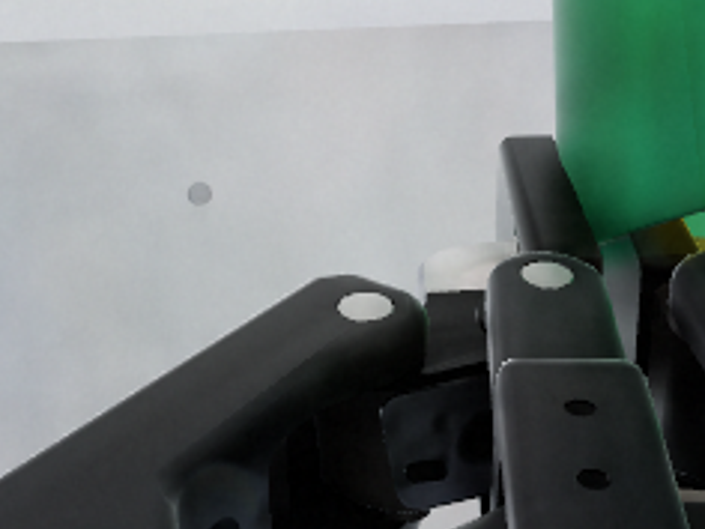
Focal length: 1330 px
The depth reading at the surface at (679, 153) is 13.9 cm.
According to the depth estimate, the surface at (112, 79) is 42.5 cm from the camera.
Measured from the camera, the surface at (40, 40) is 41.7 cm away.
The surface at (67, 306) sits 40.8 cm from the camera.
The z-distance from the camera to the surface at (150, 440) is 10.7 cm.
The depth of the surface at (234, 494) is 11.1 cm.
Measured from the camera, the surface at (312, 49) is 45.4 cm away.
